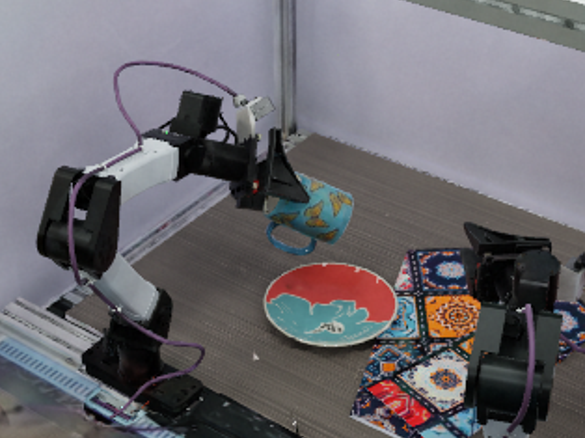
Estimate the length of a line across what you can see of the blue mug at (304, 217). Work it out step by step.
True span ~ 13.2 cm
Edge pixels: (264, 200), (342, 233)
Span in the image = sqrt((342 - 264)**2 + (233 - 200)**2) = 85 px
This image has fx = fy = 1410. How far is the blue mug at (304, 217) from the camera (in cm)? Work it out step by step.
Distance from the camera = focal length * true span / span in the image = 1410 * 13.2 / 85 = 219.0 cm
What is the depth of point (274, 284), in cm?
232.5
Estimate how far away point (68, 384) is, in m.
2.179
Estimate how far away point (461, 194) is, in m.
2.546
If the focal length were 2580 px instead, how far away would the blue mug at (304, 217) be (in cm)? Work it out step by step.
Distance from the camera = focal length * true span / span in the image = 2580 * 13.2 / 85 = 400.7 cm
